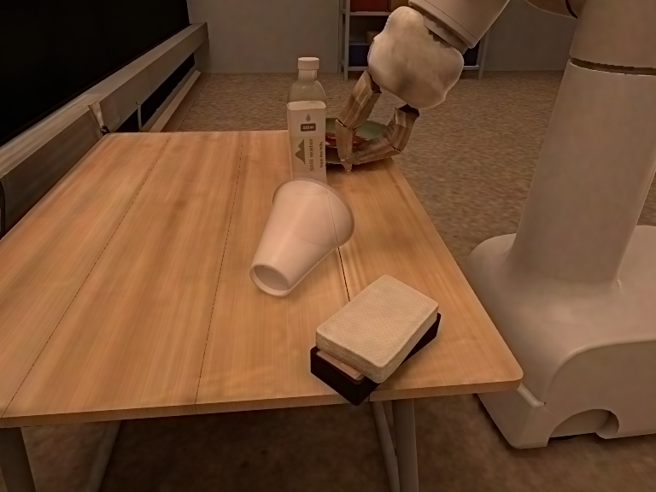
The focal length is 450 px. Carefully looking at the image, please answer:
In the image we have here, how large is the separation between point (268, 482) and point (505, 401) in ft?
1.47

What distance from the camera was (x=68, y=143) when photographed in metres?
1.20

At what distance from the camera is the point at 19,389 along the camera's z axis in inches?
15.72

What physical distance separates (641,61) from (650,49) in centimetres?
1.5

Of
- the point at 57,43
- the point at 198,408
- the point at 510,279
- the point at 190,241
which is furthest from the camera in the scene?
the point at 57,43

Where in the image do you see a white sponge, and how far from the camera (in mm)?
(377, 312), 422 mm

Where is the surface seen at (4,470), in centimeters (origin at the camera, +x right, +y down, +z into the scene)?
(-34.0, 23.6, 47.5)

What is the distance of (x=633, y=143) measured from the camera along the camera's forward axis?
24.99 inches

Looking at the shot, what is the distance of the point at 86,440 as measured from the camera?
0.87 meters

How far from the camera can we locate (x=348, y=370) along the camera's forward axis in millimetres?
386

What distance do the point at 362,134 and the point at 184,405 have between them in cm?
70.9

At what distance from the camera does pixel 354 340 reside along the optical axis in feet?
1.28

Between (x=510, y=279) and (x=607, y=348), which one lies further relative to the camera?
(x=510, y=279)

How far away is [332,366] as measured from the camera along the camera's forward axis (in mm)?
391

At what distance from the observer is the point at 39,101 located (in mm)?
1350

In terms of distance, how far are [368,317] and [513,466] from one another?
2.020 feet

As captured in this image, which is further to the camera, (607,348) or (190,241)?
(607,348)

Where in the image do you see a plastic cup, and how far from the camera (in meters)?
[309,219], 0.518 meters

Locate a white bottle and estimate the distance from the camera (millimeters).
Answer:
(310, 104), 685 millimeters

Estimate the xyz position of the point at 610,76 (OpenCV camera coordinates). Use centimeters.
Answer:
(38.0, -22.8, 60.9)
